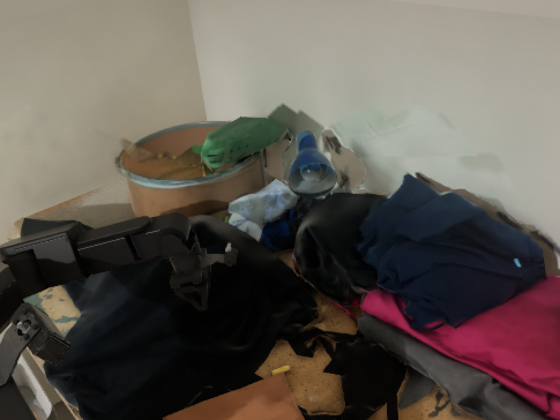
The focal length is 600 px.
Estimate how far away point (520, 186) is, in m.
1.237
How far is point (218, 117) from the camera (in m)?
2.201
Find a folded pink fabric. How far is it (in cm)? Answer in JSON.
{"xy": [540, 367], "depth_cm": 101.0}
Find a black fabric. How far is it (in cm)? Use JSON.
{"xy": [337, 269], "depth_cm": 131.5}
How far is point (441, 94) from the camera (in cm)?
131.6
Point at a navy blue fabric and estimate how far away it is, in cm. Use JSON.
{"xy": [442, 282], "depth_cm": 114.6}
